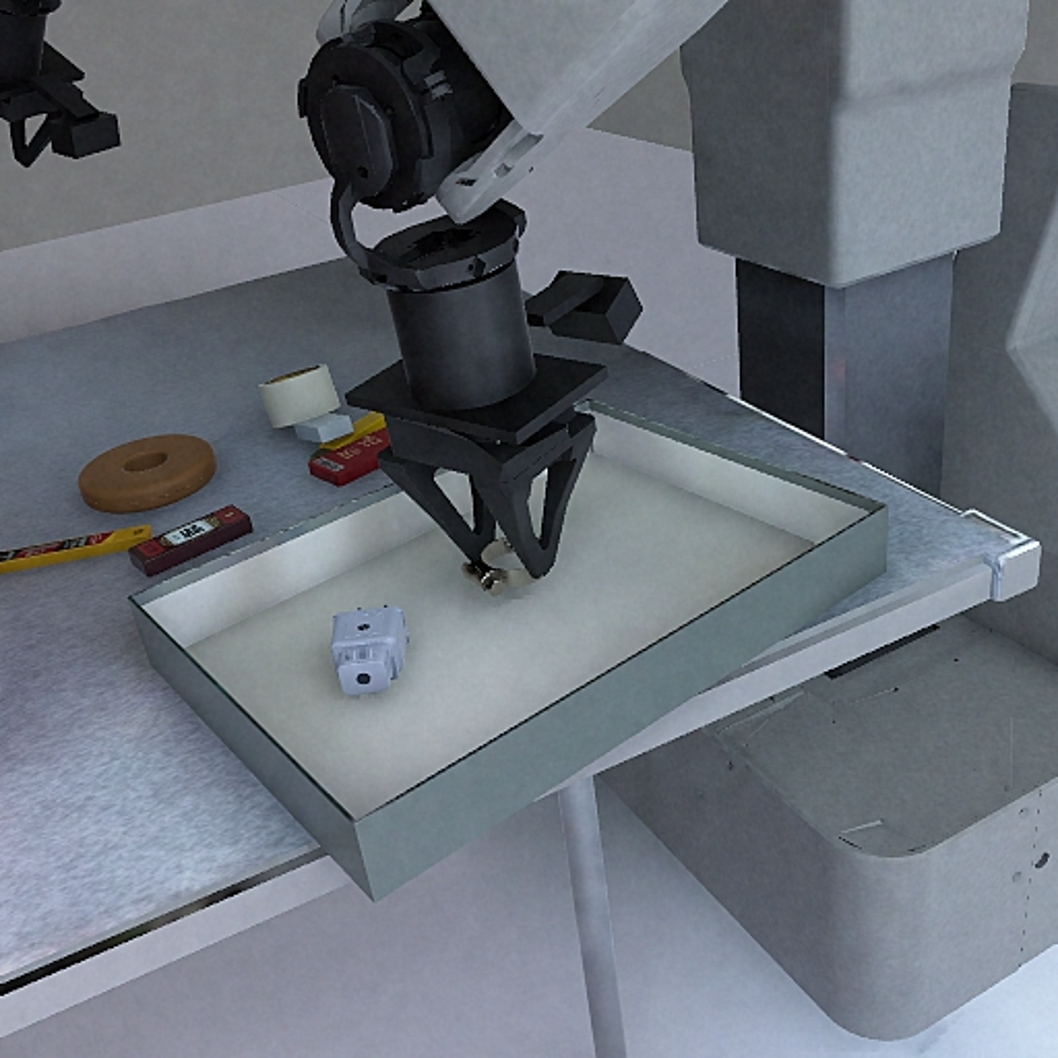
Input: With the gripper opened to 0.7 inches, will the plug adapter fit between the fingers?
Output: No
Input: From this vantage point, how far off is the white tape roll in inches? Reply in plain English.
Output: Roughly 31.0 inches from the viewpoint.
